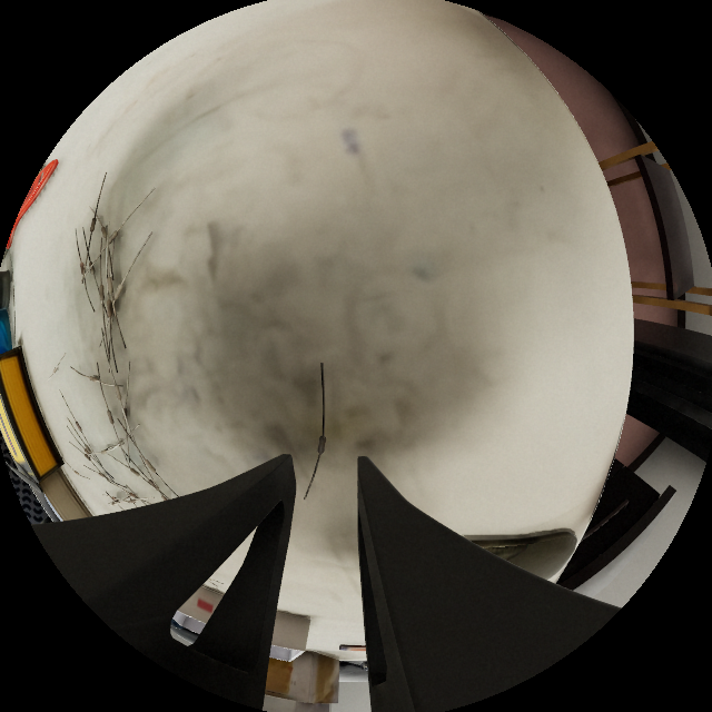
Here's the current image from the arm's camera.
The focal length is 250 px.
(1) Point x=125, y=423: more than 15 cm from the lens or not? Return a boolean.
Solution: false
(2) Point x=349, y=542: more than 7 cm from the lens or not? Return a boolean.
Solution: true
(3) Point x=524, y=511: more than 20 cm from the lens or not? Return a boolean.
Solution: false
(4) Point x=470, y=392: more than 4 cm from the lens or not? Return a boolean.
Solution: true
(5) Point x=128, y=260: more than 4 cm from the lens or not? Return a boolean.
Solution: true
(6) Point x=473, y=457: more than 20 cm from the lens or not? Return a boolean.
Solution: false
